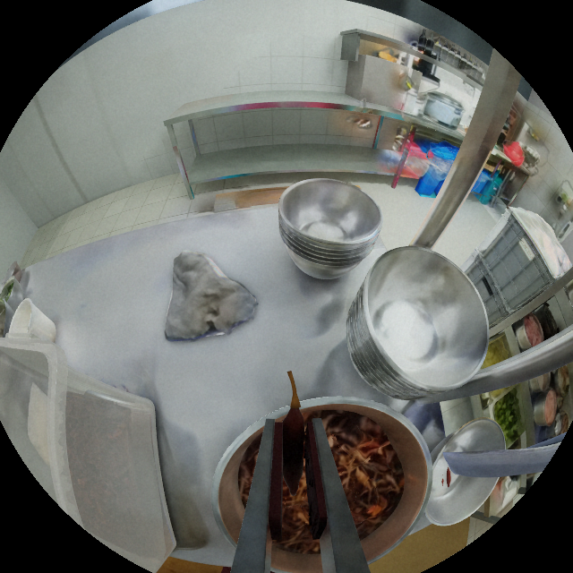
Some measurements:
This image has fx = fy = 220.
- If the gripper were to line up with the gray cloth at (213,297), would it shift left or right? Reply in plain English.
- The answer is left.
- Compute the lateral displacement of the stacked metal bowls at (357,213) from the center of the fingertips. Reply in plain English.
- About 117 mm to the right, I think.
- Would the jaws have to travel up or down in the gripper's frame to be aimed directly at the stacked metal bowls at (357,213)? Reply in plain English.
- Go up.
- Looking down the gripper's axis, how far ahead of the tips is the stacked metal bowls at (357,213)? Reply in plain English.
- 282 mm in the pointing direction.
